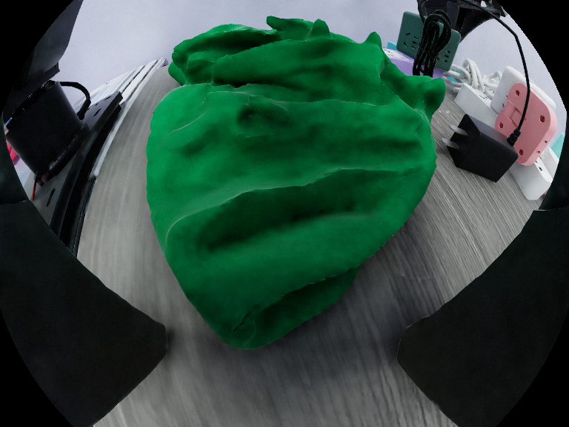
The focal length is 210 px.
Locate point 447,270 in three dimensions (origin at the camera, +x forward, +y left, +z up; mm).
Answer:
(74, -78, -27)

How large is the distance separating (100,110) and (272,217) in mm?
215

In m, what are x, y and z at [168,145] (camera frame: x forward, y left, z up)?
(0.078, 0.051, 0.030)

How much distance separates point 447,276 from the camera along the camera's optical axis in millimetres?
73

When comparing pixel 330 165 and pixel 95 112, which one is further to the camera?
pixel 95 112

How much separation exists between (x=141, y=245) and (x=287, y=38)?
14.3 centimetres

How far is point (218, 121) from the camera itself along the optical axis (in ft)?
0.287

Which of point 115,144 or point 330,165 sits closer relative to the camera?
point 330,165

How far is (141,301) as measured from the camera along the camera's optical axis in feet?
0.226

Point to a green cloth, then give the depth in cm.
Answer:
(258, 124), 8.5 cm

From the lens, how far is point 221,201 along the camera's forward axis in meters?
0.061

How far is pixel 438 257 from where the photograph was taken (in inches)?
3.08

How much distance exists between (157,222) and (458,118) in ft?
0.902

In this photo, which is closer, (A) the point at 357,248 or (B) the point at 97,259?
(A) the point at 357,248

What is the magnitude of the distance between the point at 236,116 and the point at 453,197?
0.425 ft

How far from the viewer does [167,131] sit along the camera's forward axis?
0.285ft

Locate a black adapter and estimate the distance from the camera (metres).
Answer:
[477, 158], 0.094 metres

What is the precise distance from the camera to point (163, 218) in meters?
0.063

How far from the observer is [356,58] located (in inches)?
3.13
